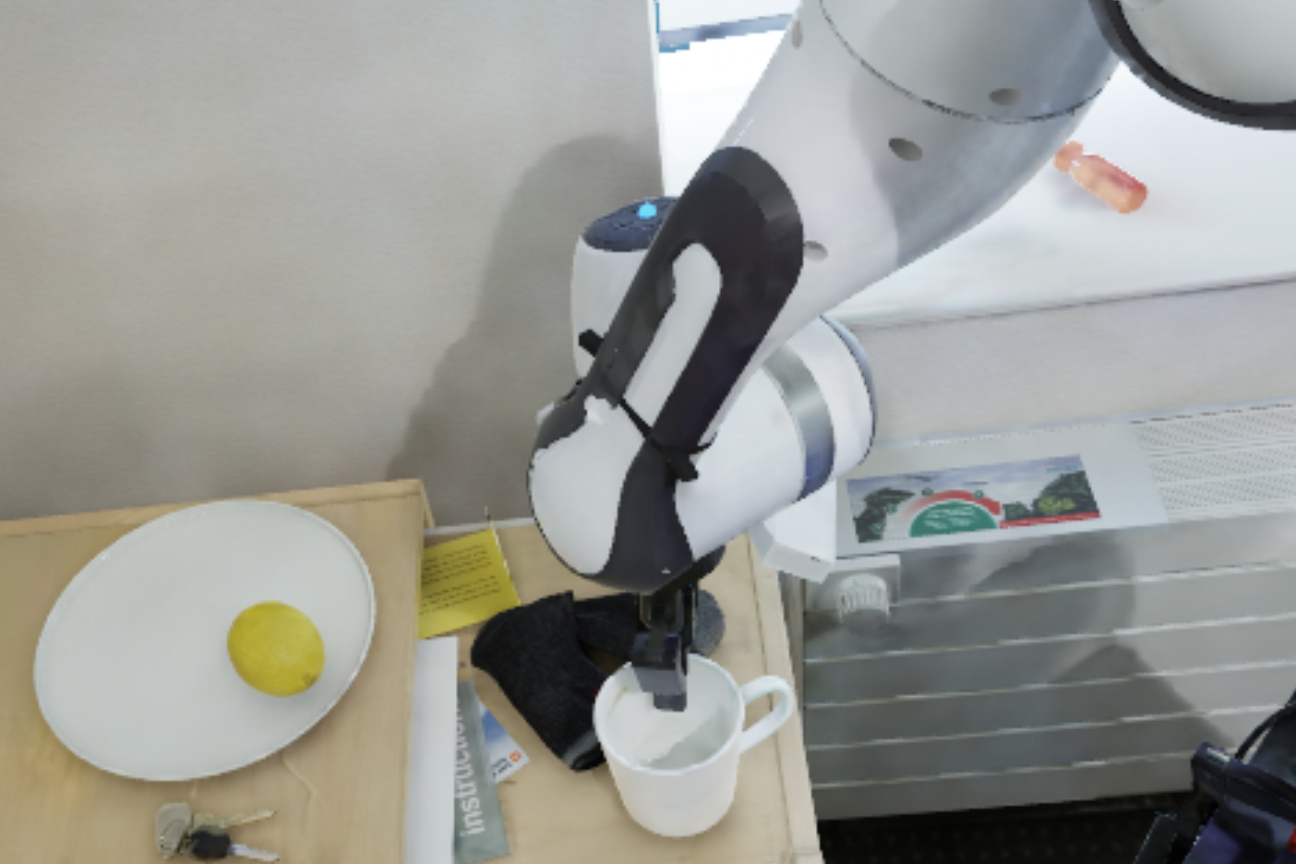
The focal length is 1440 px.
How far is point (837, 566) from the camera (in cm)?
122.7
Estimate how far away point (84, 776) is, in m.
1.050
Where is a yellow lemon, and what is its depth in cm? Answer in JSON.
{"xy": [289, 652], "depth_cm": 101.7}
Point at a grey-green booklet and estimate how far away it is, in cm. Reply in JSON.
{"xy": [488, 832], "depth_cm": 100.5}
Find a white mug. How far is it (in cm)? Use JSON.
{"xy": [674, 798], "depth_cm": 92.6}
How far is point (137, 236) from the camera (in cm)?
113.1
